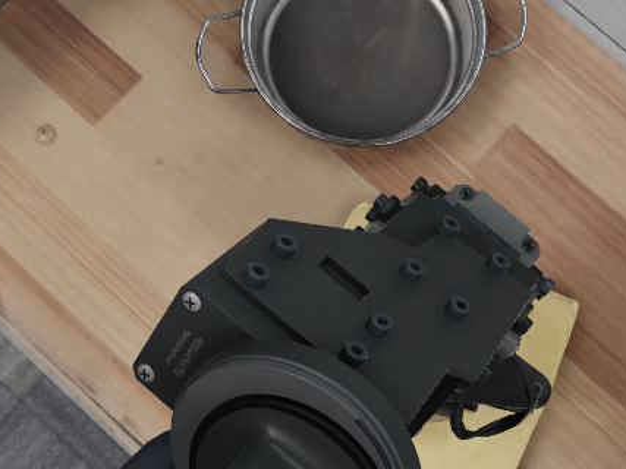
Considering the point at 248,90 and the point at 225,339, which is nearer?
the point at 225,339

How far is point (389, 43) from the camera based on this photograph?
50.0cm

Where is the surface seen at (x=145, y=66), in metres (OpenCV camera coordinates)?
(-0.071, -0.071, 0.499)

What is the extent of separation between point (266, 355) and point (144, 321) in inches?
10.93

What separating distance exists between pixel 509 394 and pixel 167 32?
0.22 m

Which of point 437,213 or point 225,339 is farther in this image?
point 437,213

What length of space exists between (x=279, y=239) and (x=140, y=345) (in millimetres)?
258

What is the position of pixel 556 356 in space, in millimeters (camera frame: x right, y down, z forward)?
(96, 48, 464)

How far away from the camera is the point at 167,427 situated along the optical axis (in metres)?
0.47

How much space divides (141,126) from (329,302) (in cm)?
28.4

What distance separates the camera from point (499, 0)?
50.7cm

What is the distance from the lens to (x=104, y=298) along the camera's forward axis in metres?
0.48

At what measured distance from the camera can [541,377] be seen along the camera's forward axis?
378 mm

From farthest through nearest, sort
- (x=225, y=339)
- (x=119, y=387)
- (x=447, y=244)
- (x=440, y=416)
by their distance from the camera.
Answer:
(x=119, y=387) → (x=440, y=416) → (x=447, y=244) → (x=225, y=339)

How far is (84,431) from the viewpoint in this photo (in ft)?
3.46

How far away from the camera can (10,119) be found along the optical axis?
1.619ft

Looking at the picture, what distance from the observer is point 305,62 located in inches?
19.60
